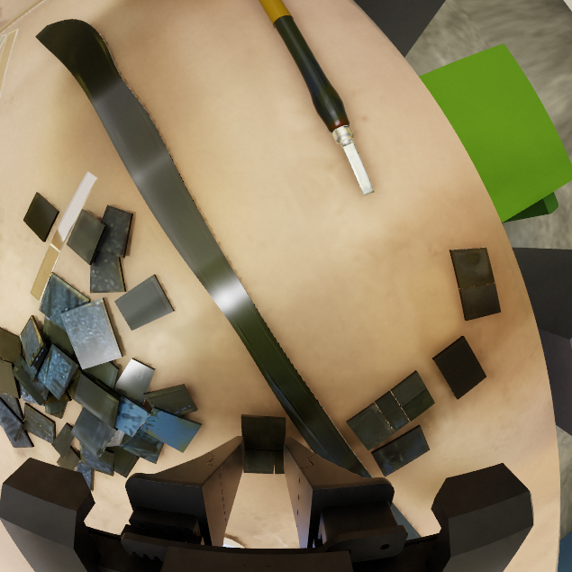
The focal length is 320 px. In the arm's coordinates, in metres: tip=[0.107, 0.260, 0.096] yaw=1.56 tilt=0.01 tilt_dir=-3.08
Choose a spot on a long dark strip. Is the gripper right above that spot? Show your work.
Long dark strip: pixel (314, 424)
Going straight down, the gripper lands at: (267, 421)
Error right in the picture ≈ 0.028 m
Error up in the picture ≈ -0.001 m
Picture right, in the arm's axes = (cos(yaw), sin(yaw)) = (cos(1.56), sin(1.56)) = (0.011, 1.000)
Picture up, in the arm's axes = (-sin(yaw), cos(yaw)) = (-1.000, 0.011)
Move = error right * picture right + error up * picture up = 0.028 * (0.011, 1.000) + (-0.001) * (-1.000, 0.011) = (0.001, 0.028) m
New position = tip + move = (0.107, 0.260) + (0.001, 0.028) = (0.108, 0.288) m
Distance to move = sqrt(0.001^2 + 0.028^2) = 0.028 m
Lined up (within 0.02 m)? 0.028 >= 0.02, so no
